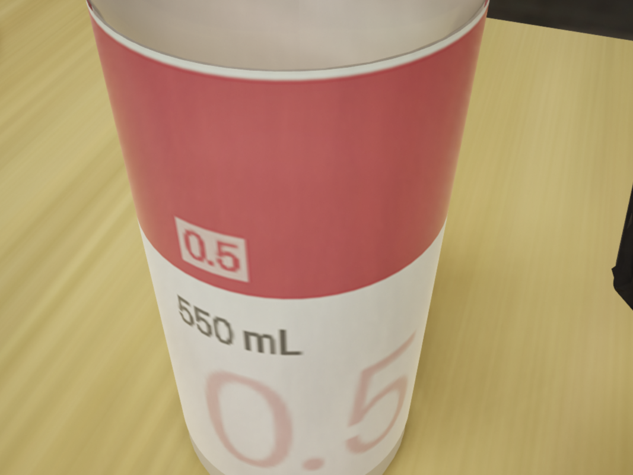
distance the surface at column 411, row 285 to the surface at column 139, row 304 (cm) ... 12.7
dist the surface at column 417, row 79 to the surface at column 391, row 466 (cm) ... 12.6
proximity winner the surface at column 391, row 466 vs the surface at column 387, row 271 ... surface at column 387, row 271
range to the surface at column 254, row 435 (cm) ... 14.4
